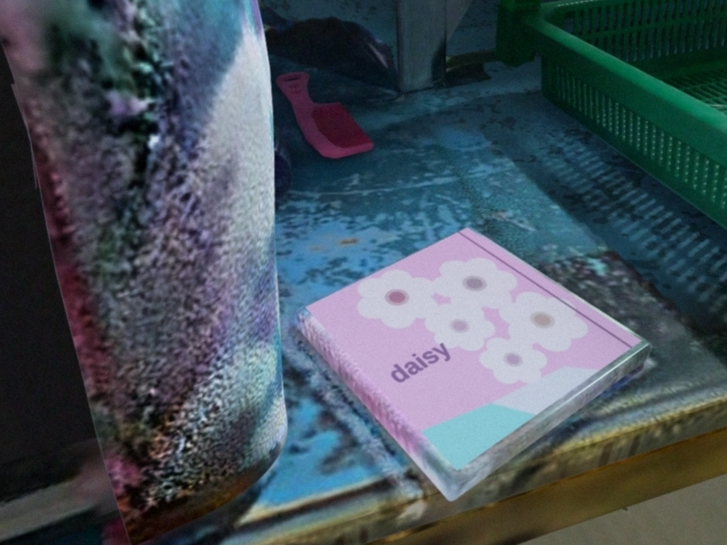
How far does the pink picture case seen at x=513, y=356 lie from the point of view of this shot in mm? Digits only.

243

For this image, determine the depth of the patterned fabric seen at x=193, y=331. Measure in mm. Digits only.

150

what depth is the surface at x=157, y=54 at
Measure in mm. Digits only.

109

